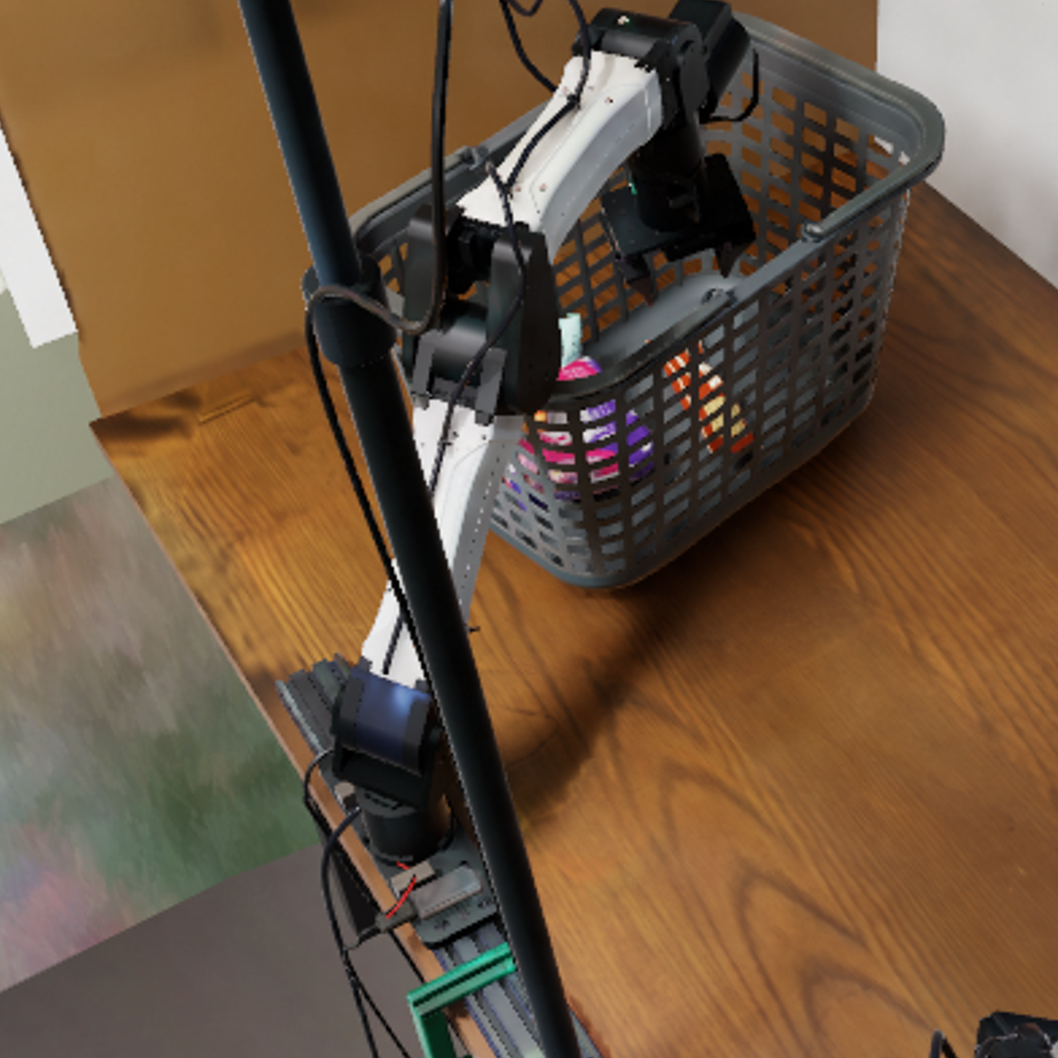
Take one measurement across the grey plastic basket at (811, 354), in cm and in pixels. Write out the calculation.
Actual size ≈ 45.8 cm
Edge pixels: (638, 579), (798, 35)
Size in pixels = √((798 - 638)² + (579 - 35)²) = 567 px
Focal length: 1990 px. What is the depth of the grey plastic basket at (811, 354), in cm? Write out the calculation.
Distance from the camera = focal length · actual size / size in pixels = 1990 · 45.8 / 567 = 160.7 cm
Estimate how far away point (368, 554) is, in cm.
171.1
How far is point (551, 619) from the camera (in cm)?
163.4
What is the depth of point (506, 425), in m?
1.328
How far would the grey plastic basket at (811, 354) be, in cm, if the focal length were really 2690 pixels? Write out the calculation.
Distance from the camera = focal length · actual size / size in pixels = 2690 · 45.8 / 567 = 217.3 cm
